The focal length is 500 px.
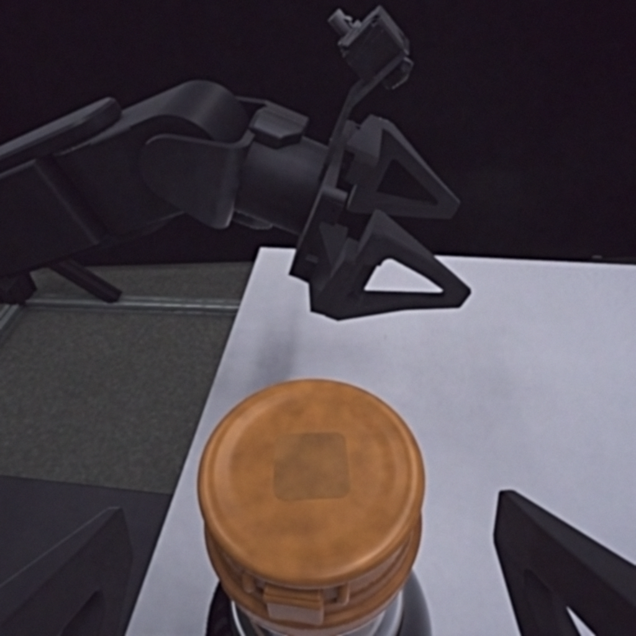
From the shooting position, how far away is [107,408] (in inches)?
48.26

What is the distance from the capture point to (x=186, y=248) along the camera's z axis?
1.571 metres

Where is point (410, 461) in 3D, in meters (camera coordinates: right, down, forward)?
(0.016, 0.025, 0.087)

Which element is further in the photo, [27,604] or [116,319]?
[116,319]

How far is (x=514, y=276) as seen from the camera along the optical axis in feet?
1.672

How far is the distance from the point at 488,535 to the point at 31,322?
1.483 metres

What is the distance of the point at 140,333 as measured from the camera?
142.0 centimetres

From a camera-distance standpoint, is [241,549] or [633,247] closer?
[241,549]

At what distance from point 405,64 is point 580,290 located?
1.083 feet

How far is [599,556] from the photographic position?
0.245 feet

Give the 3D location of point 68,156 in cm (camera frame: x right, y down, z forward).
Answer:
(-14.6, -9.4, 29.5)

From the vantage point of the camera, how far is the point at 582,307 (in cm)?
47.2

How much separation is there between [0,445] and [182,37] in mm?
1028

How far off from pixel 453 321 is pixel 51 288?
1.473m

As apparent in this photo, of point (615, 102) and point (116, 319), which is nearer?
point (615, 102)

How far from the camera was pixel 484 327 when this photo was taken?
1.491ft

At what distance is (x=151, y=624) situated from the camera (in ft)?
0.923
